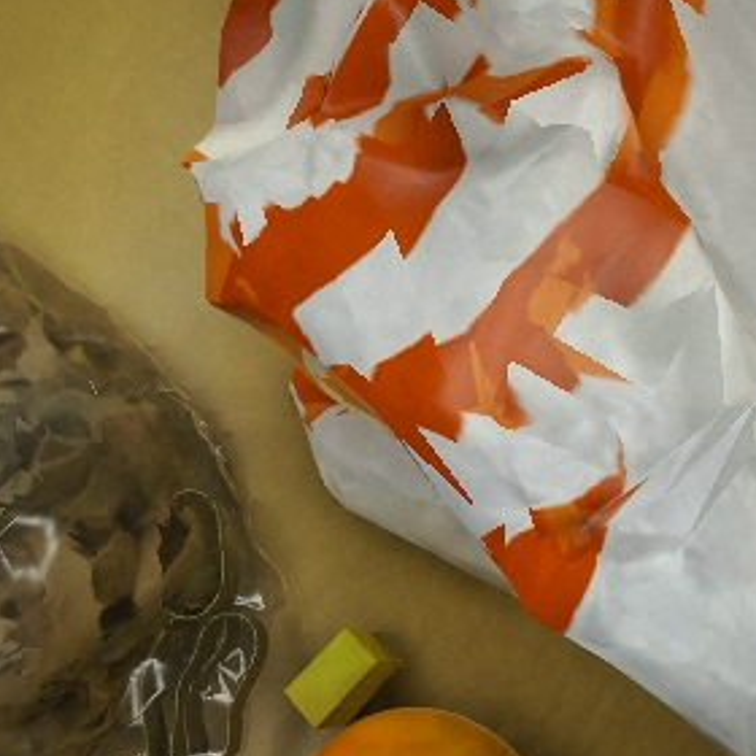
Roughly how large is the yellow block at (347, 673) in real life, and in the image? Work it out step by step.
True size ≈ 3.2 cm
Opposite edges: (305, 716), (380, 641)
Apparent size = sqrt((380 - 305)^2 + (716 - 641)^2) = 106 px
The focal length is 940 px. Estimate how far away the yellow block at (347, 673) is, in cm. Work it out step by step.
Depth = focal length * true size / apparent size = 940 * 3.2 / 106 = 28.4 cm
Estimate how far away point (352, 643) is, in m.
0.268
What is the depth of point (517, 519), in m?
0.187
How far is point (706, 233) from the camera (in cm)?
19.4
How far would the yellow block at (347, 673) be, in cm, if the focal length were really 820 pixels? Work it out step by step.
Depth = focal length * true size / apparent size = 820 * 3.2 / 106 = 24.8 cm
